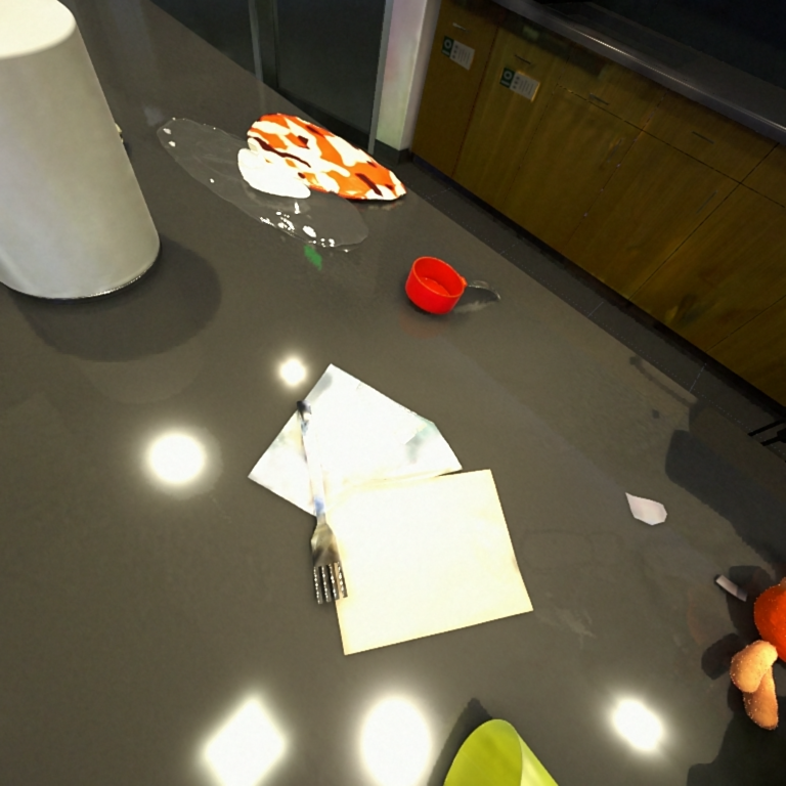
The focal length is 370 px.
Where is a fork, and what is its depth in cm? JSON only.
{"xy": [322, 547], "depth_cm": 32.2}
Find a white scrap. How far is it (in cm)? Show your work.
Pixel: (651, 514)
Opposite edges: (629, 505), (666, 517)
Apparent size = √((666 - 629)² + (517 - 505)²) = 39 px
Actual size ≈ 4.1 cm
Depth = focal length · actual size / apparent size = 370 · 4.1 / 39 = 38.9 cm
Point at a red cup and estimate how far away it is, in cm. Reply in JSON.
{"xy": [443, 286], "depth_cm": 53.3}
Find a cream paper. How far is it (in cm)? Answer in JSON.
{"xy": [393, 578], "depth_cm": 32.4}
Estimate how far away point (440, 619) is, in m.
0.314
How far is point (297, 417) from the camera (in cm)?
38.7
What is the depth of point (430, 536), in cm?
34.8
